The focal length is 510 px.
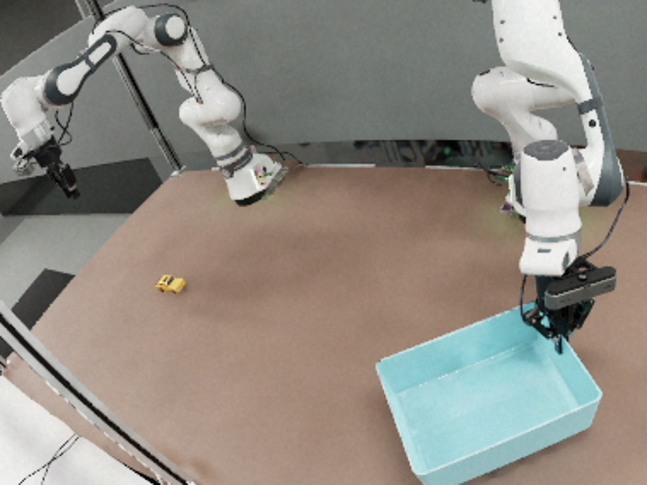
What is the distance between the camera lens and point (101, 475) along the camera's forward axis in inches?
44.76

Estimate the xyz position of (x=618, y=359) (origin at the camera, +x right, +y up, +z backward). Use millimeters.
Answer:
(568, -218, -841)

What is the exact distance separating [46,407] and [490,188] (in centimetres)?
153.0

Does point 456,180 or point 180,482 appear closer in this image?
point 180,482

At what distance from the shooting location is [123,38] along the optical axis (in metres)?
1.315

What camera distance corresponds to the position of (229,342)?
4.272 ft

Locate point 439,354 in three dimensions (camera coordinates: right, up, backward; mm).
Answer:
(208, -201, -880)

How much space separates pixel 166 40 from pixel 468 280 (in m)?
1.092

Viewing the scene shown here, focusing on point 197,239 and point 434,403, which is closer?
point 434,403

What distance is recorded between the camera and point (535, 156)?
0.668 m

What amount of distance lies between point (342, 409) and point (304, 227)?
69.5 cm

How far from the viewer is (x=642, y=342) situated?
0.846m

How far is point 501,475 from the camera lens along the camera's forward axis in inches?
30.16

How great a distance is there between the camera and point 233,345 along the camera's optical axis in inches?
50.66

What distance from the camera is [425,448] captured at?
808 millimetres

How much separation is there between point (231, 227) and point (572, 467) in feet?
4.394

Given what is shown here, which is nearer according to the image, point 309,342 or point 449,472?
point 449,472
